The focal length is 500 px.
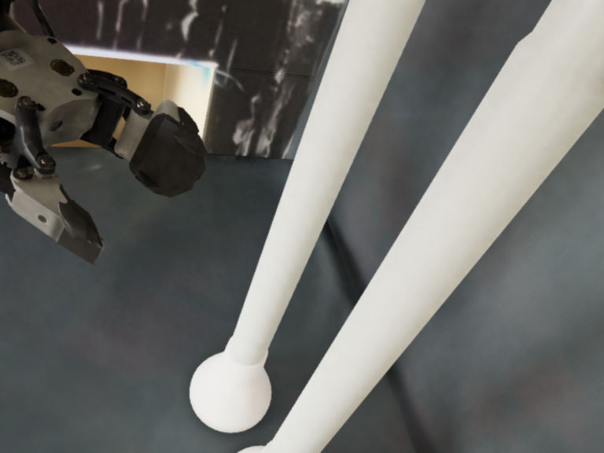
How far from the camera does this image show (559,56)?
117 millimetres

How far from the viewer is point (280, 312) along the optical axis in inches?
12.43

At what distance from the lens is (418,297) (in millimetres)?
175

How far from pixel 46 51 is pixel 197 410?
0.891 ft

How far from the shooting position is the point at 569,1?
0.113m

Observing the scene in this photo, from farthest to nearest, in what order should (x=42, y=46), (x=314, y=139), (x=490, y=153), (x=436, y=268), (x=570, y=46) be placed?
1. (x=42, y=46)
2. (x=314, y=139)
3. (x=436, y=268)
4. (x=490, y=153)
5. (x=570, y=46)

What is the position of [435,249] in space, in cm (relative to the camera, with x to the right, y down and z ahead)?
(4.2, 0.7, 16.0)

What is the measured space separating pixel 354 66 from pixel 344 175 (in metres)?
0.058

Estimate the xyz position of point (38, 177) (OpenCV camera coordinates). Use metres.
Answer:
(-0.133, -0.025, 0.253)

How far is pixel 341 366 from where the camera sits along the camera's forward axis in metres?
0.217

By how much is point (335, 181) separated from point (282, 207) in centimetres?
3.5

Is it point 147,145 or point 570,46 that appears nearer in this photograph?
point 570,46

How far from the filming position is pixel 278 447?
0.950ft

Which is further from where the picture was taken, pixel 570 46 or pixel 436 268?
pixel 436 268

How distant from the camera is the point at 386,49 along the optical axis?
0.190 meters

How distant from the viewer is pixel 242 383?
37.1 centimetres

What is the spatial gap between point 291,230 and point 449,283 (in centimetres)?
10.8
